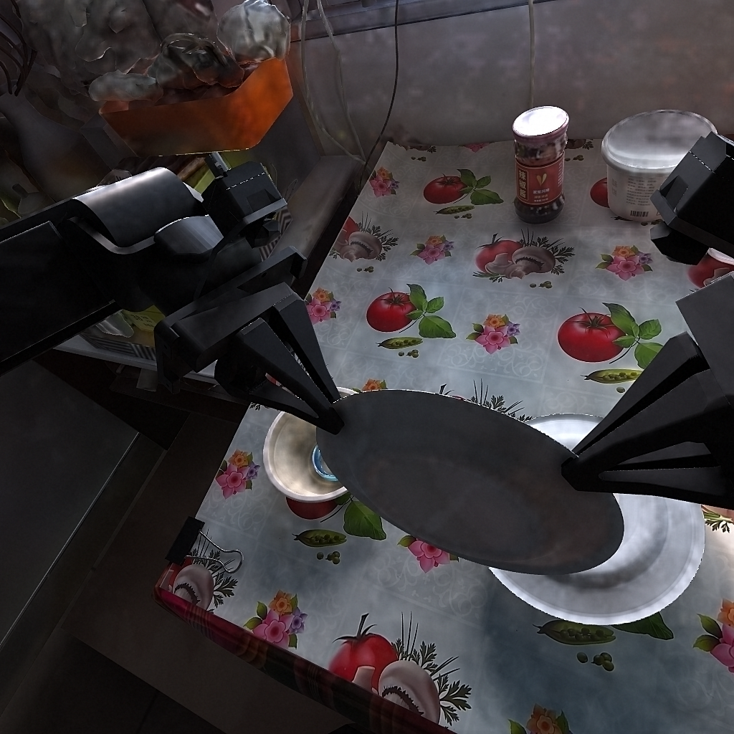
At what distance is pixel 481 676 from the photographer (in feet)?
1.31

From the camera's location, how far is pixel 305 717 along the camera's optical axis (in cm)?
101.9

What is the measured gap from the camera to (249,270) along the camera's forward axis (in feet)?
0.90

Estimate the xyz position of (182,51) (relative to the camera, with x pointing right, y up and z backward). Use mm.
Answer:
(-267, 456, -689)

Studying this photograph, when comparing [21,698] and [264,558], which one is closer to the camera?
[264,558]

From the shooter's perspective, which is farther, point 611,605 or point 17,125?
point 17,125

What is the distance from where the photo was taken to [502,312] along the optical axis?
1.972 feet

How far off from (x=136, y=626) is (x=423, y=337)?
45.63 inches

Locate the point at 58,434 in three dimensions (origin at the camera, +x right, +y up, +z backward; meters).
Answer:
(-0.800, -0.174, -1.233)

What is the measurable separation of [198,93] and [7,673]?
56.93 inches

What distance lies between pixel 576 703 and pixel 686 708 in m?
0.08

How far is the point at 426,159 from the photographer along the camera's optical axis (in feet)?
2.70

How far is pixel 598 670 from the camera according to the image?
1.251 ft

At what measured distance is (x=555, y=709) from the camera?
0.38 m

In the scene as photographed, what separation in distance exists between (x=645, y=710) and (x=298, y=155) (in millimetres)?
890

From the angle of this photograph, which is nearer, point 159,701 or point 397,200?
point 397,200

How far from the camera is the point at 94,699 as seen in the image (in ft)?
3.83
